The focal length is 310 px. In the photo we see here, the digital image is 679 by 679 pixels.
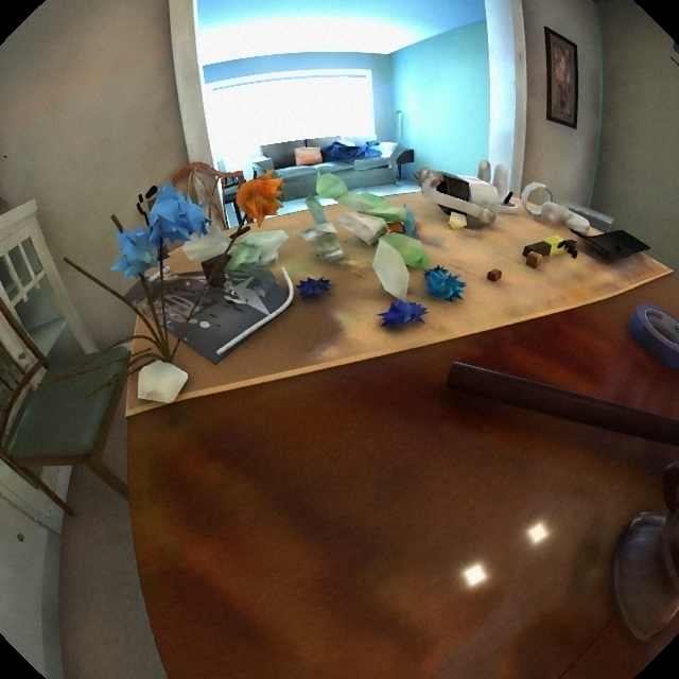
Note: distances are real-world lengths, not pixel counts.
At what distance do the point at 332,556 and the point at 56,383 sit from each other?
110.9cm

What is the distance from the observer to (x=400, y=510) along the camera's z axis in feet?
0.540

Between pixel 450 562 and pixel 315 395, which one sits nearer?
pixel 450 562

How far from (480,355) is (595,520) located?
0.577 feet

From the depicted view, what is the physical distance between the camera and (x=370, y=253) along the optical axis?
456 millimetres

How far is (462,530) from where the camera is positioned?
14.9cm

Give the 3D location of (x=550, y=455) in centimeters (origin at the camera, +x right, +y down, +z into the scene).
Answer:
(15.2, 8.4, 17.6)

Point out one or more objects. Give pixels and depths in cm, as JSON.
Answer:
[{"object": "artificial flowers", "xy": [260, 198], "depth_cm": 20.5}, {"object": "long dark rod", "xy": [547, 401], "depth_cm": 17.9}, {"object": "blue tape roll", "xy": [643, 314], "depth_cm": 25.5}, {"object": "headset", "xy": [468, 188], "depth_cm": 50.8}, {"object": "paper star", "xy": [444, 285], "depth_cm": 32.8}, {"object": "folded paper", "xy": [385, 262], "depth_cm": 32.1}]

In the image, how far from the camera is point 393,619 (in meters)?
0.113

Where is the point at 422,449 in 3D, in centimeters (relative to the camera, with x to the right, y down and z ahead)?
(5.7, 7.5, 19.8)

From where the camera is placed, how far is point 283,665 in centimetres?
9.3

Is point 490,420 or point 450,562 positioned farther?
point 490,420

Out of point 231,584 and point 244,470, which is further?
point 244,470

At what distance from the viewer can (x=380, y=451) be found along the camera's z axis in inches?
7.87

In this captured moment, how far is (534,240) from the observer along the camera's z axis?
0.494 metres

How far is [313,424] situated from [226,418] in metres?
0.071

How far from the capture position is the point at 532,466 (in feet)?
0.568

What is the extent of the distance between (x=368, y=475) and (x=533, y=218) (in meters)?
0.738
